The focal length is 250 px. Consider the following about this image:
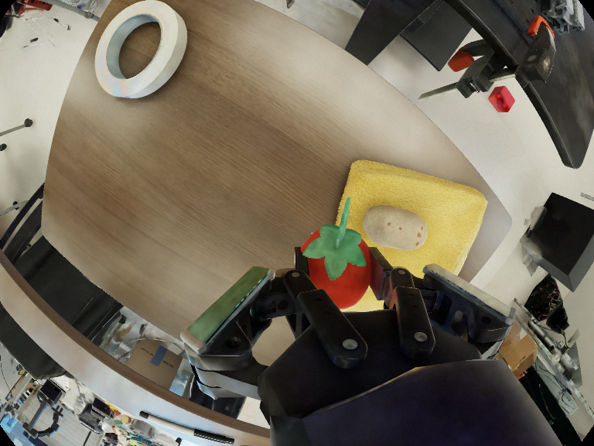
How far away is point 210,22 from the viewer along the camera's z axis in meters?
0.18

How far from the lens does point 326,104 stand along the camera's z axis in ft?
0.72

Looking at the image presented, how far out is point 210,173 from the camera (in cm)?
24.4

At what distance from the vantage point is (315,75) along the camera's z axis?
0.687 feet

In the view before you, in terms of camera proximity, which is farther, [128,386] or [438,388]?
[128,386]

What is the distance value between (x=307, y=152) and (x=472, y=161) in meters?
1.05

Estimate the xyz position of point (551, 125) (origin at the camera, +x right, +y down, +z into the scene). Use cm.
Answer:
(28.1, -10.7, 15.3)

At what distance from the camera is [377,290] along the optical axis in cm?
14.2

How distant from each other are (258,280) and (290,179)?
0.15m

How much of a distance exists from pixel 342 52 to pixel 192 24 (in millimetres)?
160

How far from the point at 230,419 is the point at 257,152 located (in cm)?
31.1

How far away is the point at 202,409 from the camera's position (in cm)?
21.9

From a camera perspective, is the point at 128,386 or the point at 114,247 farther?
the point at 114,247

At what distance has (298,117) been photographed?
225 mm

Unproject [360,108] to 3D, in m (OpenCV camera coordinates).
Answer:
(0.062, -0.113, 0.220)

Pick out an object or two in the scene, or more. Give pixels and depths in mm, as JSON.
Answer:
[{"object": "tape roll", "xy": [130, 20], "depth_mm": 159}, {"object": "beige potato", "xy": [404, 223], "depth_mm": 203}, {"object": "red tomato", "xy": [328, 270], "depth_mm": 141}, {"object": "marker", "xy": [182, 428], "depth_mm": 219}]

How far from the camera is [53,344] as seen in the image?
19.0cm

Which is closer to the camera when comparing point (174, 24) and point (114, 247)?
point (174, 24)
